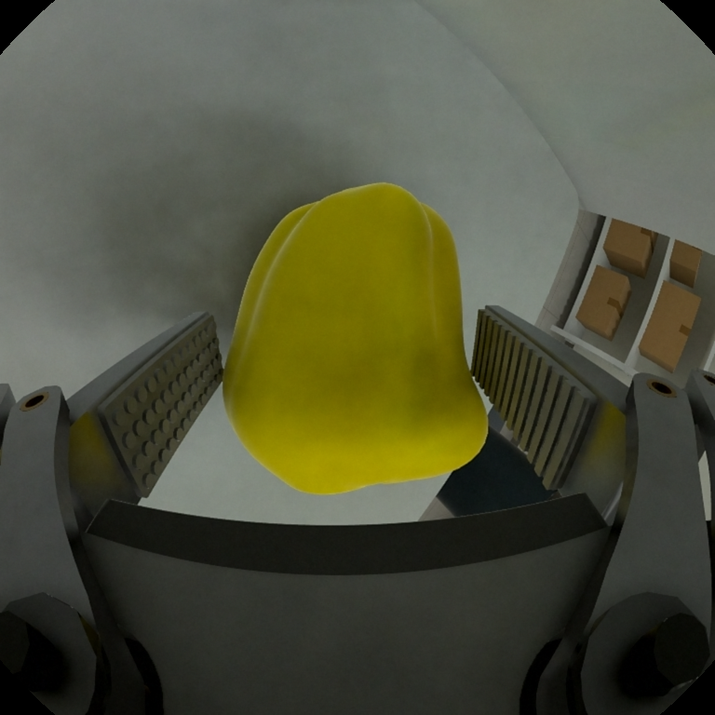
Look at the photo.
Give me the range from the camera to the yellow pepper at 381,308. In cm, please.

About 6.0 cm.

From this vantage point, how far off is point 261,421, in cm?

6.8 cm or so.

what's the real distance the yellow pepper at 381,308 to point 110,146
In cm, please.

Roughly 11.2 cm.

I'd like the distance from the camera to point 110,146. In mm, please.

That's 72 mm.

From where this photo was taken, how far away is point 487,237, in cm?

I'd estimate 18.0 cm.

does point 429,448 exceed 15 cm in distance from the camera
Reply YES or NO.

NO

